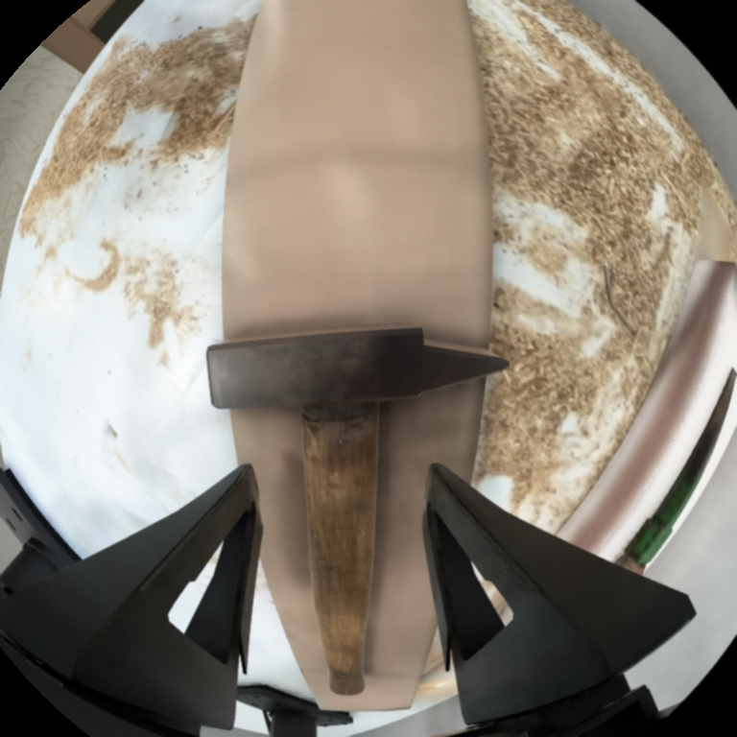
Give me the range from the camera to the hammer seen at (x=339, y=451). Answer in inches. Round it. The hammer seen at (x=339, y=451) sits about 4in away.
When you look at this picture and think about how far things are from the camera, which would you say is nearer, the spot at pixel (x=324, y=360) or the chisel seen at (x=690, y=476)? Should be the spot at pixel (x=324, y=360).
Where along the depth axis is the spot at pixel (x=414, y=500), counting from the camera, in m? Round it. It's roughly 0.14m from the lens.
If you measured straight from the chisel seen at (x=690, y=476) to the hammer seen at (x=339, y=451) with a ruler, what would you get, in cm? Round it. It comes to 23cm.
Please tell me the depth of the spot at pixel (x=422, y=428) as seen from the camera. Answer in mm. Roughly 126mm from the viewpoint.
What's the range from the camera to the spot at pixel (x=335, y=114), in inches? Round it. Maybe 4in.
